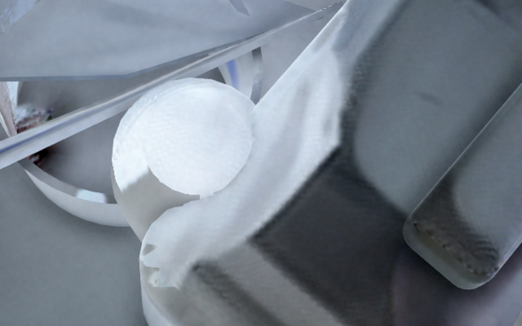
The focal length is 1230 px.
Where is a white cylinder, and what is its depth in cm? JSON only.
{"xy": [180, 121], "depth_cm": 34.2}
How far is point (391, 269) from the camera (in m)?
0.338
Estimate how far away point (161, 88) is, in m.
0.358
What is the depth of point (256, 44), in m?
0.377
